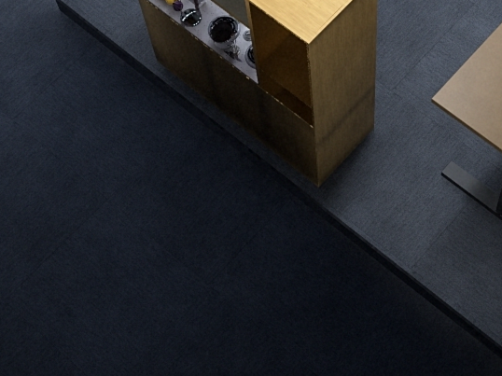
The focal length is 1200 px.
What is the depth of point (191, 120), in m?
5.321
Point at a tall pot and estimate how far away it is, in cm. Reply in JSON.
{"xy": [218, 29], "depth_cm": 481.2}
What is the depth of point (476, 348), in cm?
484.6
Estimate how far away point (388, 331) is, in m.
4.883
